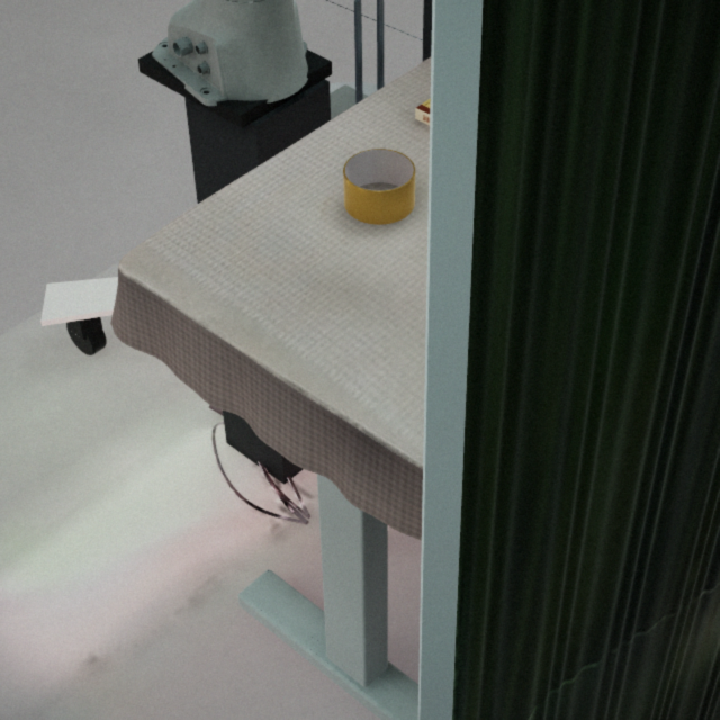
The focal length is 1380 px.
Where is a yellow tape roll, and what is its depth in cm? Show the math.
Location: (356, 171)
Edges: (343, 186), (415, 186)
Apparent size = 415 − 343 = 72 px
True size ≈ 8.5 cm
Distance = focal length × true size / apparent size = 1380 × 8.5 / 72 = 162.9 cm
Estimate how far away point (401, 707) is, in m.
1.958
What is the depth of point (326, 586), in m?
1.885
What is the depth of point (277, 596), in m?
2.098
